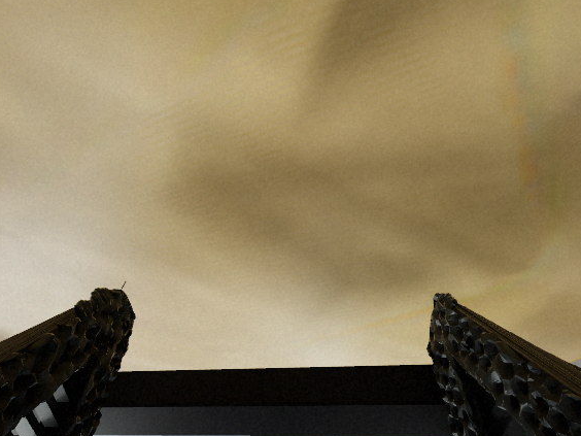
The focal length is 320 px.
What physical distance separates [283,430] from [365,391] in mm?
29

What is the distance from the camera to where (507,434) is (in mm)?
70

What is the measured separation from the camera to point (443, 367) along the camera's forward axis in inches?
3.52

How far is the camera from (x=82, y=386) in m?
0.078

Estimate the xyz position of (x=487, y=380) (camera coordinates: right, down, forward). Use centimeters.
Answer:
(4.4, 3.6, 7.0)

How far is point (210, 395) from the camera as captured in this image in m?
0.103

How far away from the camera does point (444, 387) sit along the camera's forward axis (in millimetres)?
89

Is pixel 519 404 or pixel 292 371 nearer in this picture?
pixel 519 404

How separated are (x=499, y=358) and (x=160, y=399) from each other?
98mm

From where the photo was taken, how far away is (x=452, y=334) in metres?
0.085

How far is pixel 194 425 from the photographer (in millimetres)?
104

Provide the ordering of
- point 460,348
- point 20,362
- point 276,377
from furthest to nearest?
1. point 276,377
2. point 460,348
3. point 20,362

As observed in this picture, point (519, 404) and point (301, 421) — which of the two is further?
point (301, 421)

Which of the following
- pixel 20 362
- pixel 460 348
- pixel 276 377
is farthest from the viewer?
pixel 276 377

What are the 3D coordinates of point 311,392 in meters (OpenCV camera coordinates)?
(0.007, 0.054, 0.099)

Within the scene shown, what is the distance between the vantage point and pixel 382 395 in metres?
0.095

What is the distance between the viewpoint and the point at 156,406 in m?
0.102

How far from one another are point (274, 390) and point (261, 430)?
1.4 cm

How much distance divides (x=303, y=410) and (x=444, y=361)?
0.044 m

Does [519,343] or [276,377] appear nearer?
[519,343]

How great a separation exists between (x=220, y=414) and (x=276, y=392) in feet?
0.062

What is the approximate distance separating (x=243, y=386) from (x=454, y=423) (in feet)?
0.204

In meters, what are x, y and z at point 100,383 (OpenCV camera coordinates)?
(-0.051, 0.045, 0.086)
